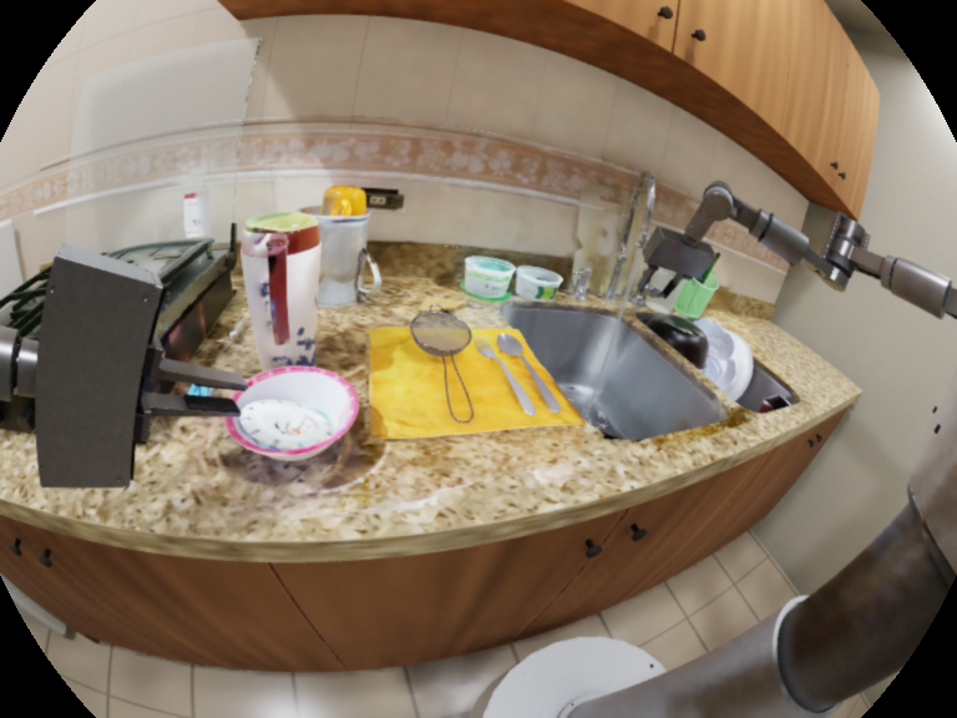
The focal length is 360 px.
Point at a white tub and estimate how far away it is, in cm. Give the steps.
Location: (546, 291)
Edge pixels: (516, 278), (556, 289)
Apparent size = sqrt((556 - 516)^2 + (289 - 278)^2) = 41 px
Actual size ≈ 9.8 cm
Distance from the camera = focal length * actual size / apparent size = 360 * 9.8 / 41 = 86.0 cm
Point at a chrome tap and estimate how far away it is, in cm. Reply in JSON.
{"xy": [616, 277], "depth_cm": 89.6}
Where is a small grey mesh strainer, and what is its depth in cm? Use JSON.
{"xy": [430, 330], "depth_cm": 56.8}
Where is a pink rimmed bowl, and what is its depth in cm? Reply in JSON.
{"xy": [345, 406], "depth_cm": 36.3}
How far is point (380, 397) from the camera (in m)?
0.429
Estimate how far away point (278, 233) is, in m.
0.320
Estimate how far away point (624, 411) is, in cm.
85.2
